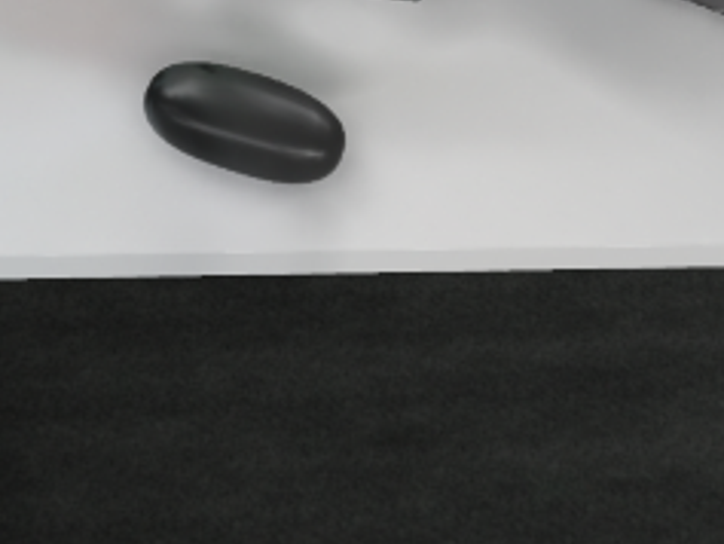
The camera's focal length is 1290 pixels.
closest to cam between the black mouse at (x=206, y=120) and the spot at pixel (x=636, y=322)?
the black mouse at (x=206, y=120)
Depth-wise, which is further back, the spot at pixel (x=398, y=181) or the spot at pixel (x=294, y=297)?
the spot at pixel (x=294, y=297)
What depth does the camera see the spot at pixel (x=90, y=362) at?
approx. 4.8 ft
